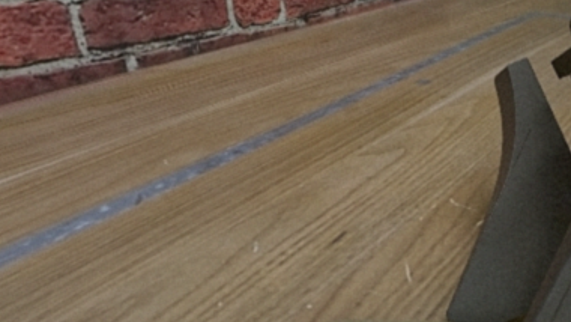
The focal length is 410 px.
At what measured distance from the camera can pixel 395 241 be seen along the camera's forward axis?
9.29 inches

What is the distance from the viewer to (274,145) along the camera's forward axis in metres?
0.353

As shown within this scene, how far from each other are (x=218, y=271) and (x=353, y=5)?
679 millimetres

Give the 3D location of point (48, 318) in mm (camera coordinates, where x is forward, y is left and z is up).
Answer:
(218, 113, -77)

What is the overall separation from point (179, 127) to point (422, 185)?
23.0cm

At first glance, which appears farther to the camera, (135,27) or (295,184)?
(135,27)

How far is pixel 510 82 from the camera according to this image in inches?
6.81

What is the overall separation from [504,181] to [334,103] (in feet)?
0.863

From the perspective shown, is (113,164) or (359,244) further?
(113,164)

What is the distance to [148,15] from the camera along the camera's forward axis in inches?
21.28

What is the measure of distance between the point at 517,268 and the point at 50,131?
1.329ft

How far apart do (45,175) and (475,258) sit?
12.45 inches

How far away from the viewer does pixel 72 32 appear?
1.644 feet

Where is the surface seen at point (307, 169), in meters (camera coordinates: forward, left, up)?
(0.315, -0.019, -0.007)

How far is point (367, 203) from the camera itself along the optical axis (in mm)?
270

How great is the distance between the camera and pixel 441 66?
1.605 feet

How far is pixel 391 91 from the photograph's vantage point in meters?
0.435

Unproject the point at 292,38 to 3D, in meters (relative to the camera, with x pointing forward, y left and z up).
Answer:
(0.648, -0.017, 0.188)

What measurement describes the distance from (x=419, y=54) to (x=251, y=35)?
257 millimetres

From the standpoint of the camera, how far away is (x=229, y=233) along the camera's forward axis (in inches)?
10.18

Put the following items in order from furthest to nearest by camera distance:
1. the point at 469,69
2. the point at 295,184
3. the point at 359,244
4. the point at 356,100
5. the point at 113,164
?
1. the point at 469,69
2. the point at 356,100
3. the point at 113,164
4. the point at 295,184
5. the point at 359,244

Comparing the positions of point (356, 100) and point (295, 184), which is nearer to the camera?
point (295, 184)

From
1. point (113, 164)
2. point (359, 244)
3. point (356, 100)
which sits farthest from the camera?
point (356, 100)
